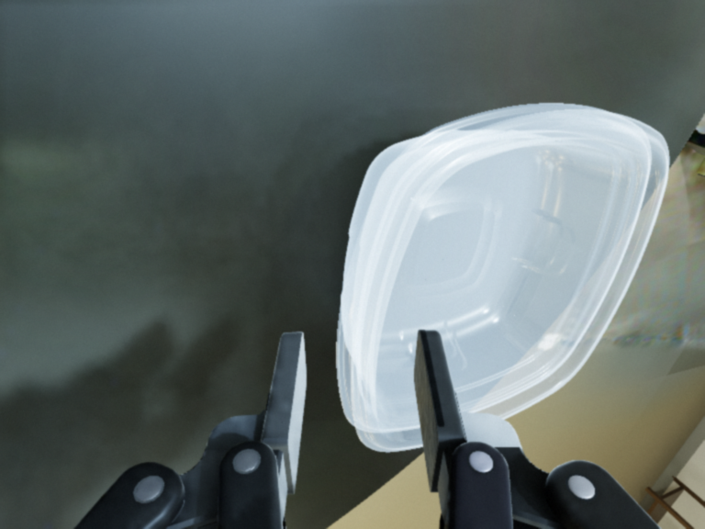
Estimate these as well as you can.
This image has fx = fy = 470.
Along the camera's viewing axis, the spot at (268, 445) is 4.0 inches out.
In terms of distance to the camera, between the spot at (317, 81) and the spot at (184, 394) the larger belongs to the spot at (184, 394).
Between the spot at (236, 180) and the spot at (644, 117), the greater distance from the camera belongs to the spot at (644, 117).
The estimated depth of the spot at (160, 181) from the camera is 7.6 inches.
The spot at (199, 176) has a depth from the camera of 7.8 inches.
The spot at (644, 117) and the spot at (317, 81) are 9.1 inches apart.
